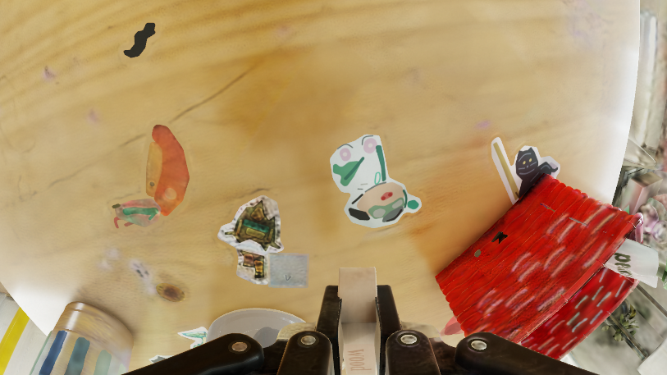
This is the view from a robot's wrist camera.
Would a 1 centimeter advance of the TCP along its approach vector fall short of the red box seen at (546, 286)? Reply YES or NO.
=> YES.
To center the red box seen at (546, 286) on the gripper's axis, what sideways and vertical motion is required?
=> 10.9 centimeters to the right, 1.6 centimeters down.
